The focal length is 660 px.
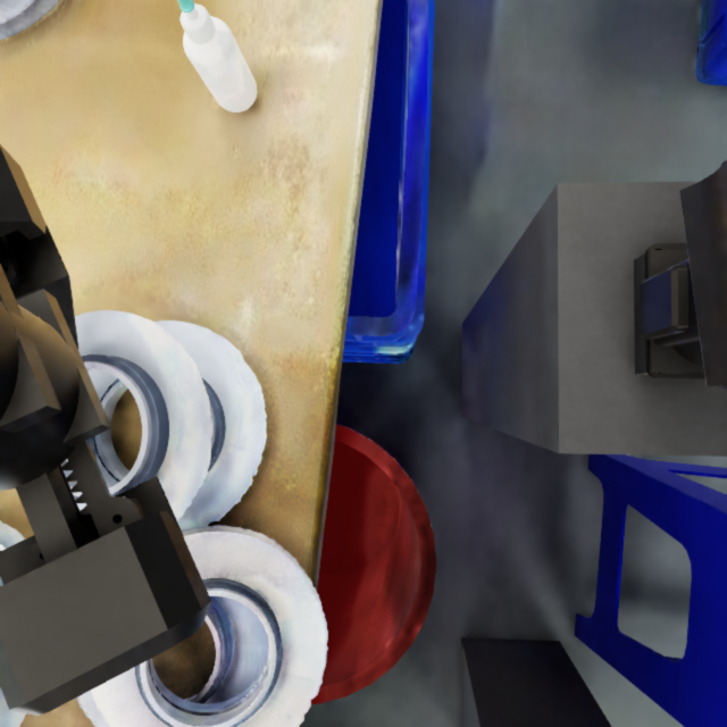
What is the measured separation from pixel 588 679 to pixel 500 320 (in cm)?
65.6

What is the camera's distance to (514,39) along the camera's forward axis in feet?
3.273

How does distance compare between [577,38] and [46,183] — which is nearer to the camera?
[46,183]

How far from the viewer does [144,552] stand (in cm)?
19.9

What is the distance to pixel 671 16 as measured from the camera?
0.982m

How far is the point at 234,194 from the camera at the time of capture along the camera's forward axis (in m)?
0.352

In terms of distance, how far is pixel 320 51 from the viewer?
13.87 inches

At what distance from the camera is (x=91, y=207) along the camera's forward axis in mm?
357

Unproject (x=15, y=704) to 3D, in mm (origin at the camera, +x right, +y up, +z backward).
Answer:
(-102, -100, -191)

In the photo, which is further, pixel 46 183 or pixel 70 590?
pixel 46 183

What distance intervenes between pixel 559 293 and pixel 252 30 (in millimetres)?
217

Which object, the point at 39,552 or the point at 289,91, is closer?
the point at 39,552

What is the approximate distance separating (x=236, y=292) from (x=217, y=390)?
2.08 inches

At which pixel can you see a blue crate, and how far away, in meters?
(377, 349), 0.690 meters

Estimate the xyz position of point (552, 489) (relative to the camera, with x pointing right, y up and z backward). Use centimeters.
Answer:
(27.7, -18.4, -95.8)

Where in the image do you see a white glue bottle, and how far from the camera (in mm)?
[222, 78], 312 mm

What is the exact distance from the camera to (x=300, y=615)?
32.1 centimetres

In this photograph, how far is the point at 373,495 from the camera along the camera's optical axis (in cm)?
97.1

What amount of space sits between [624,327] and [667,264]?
0.039m

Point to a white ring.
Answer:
(181, 703)
